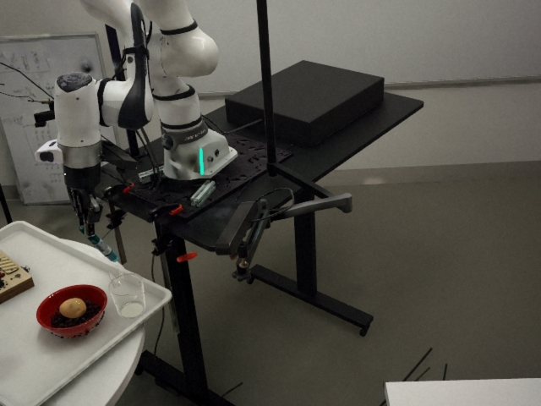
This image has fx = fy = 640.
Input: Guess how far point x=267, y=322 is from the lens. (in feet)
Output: 8.4
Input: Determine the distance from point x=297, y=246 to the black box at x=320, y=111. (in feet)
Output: 2.2
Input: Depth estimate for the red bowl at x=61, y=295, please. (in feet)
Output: 5.1
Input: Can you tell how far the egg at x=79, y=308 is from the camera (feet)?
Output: 4.9
